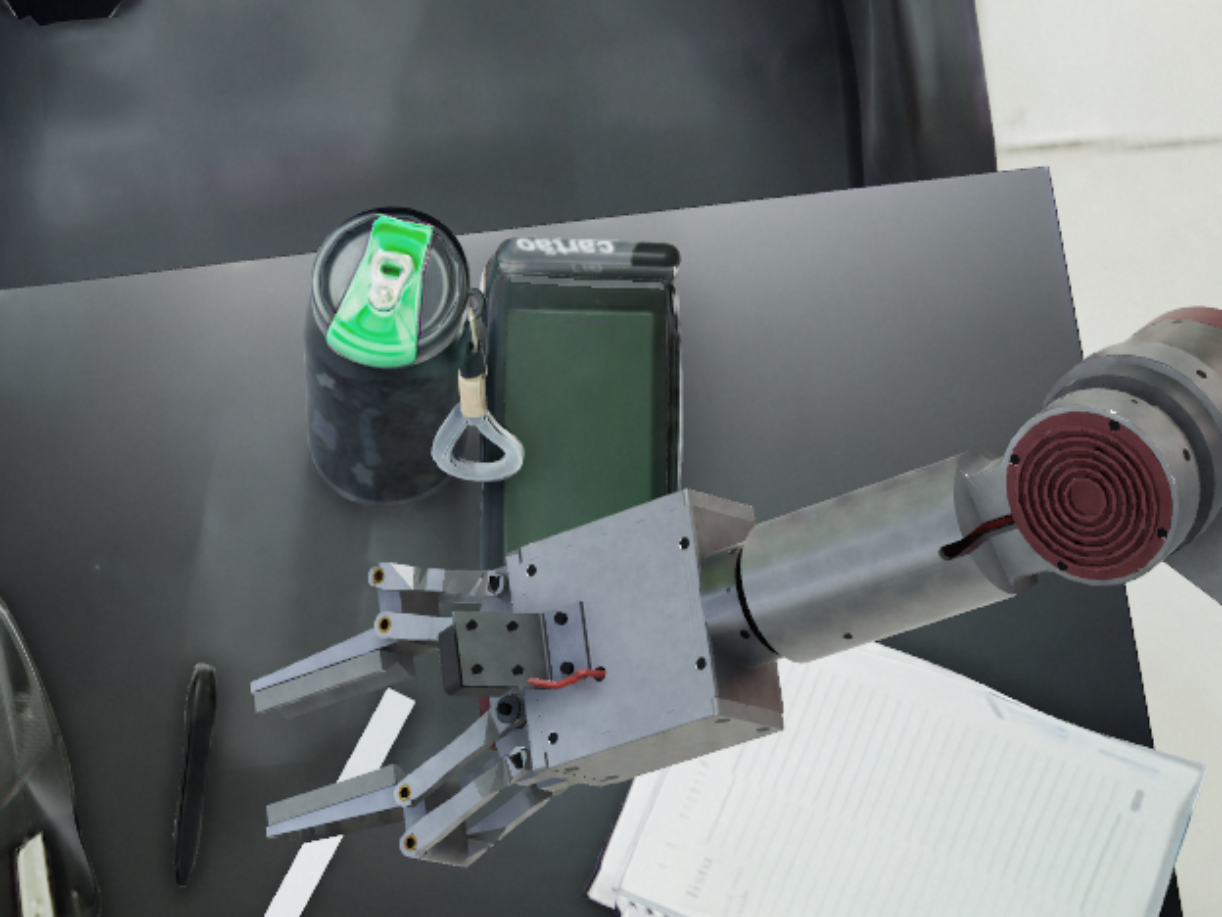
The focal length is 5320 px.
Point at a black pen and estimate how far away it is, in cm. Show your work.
Pixel: (202, 694)
Edge pixels: (178, 885), (206, 664)
Size in pixels = √((206 - 178)² + (885 - 664)²) = 223 px
Real size ≈ 9.7 cm
Depth = focal length × real size / size in pixels = 5320 × 9.7 / 223 = 231.4 cm
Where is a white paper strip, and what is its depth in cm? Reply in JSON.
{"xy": [376, 751], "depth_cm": 229.0}
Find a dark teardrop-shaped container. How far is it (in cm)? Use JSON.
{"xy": [22, 765], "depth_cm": 228.6}
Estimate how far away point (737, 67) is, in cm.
271.6
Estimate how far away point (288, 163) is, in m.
2.707
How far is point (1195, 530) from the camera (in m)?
1.748
